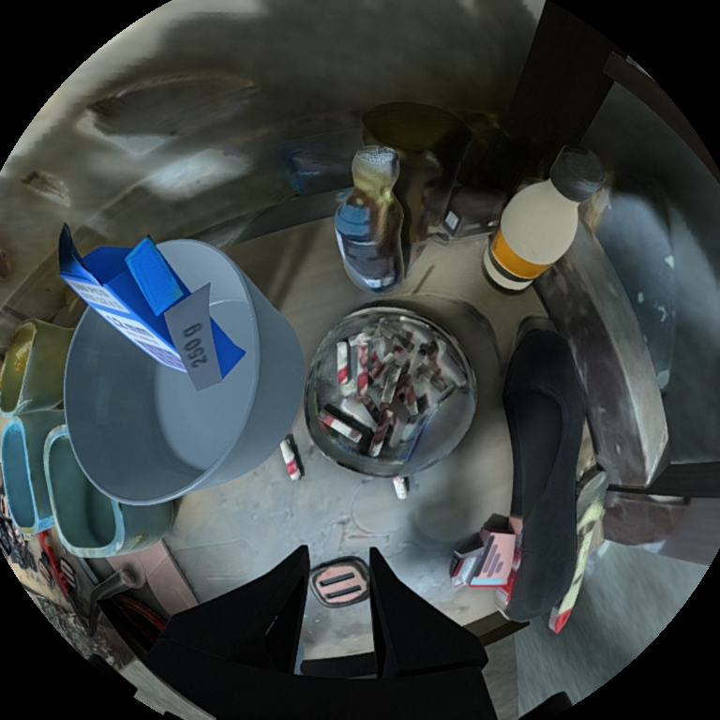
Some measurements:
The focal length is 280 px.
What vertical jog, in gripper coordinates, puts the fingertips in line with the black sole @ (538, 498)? down by 1.7 cm
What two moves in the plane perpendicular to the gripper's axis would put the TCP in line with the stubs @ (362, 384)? right by 1.1 cm / up by 6.6 cm
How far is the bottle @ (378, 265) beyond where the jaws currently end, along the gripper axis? 8.6 cm
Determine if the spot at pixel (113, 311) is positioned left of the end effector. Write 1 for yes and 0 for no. 1
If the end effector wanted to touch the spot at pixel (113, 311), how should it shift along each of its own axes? left by 11.6 cm / up by 11.3 cm / forward by 0.6 cm
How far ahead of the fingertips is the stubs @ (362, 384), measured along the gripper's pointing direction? 8.3 cm
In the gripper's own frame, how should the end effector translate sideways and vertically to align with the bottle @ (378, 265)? right by 2.2 cm / up by 14.5 cm
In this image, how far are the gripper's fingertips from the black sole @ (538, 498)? 15.0 cm
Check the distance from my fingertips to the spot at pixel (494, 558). 12.8 cm
